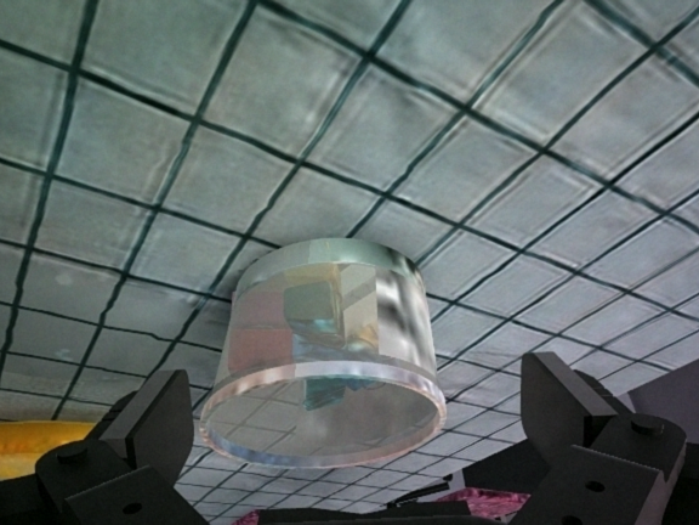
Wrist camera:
closest between the clear round tub near <330, 300> and point <124, 5> = point <124, 5>
point <410, 342> distance to camera (millimeters) = 219
point <427, 209> distance from lens (millimeters) = 231
distance camera to point <692, 291> (millimeters) = 295
point <27, 348> distance from viewpoint (millimeters) = 294
deeper of point <237, 49> and point <528, 383> = point <237, 49>
dist the clear round tub near <330, 300> to point <124, 5> (millimeters) = 119
